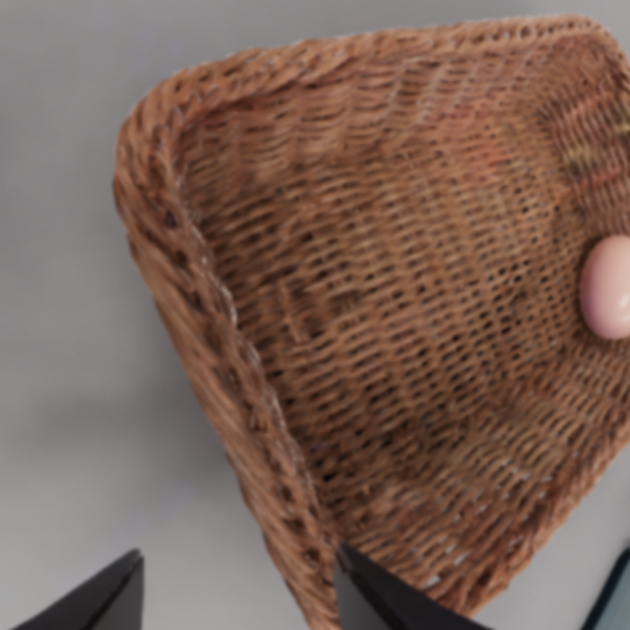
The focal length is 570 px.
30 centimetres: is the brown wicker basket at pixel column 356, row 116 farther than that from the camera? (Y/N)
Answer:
N
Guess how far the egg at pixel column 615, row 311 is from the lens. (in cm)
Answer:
26.6
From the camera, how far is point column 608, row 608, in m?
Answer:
0.315
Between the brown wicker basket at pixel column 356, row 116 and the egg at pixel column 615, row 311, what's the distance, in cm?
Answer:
17.1
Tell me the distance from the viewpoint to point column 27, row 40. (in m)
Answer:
0.173
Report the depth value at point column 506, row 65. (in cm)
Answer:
23.1
